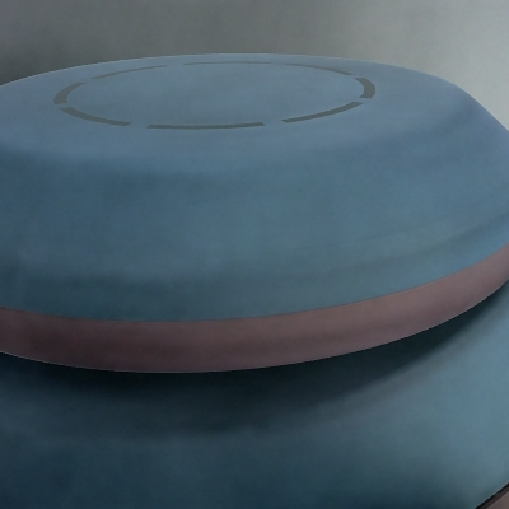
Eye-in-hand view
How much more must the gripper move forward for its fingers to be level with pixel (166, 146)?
Around 10 millimeters.
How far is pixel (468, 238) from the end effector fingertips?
Around 26 millimeters.
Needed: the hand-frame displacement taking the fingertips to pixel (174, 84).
10 millimeters left, 26 millimeters up, 33 millimeters forward.
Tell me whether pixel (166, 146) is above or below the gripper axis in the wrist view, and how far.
23 millimeters up.
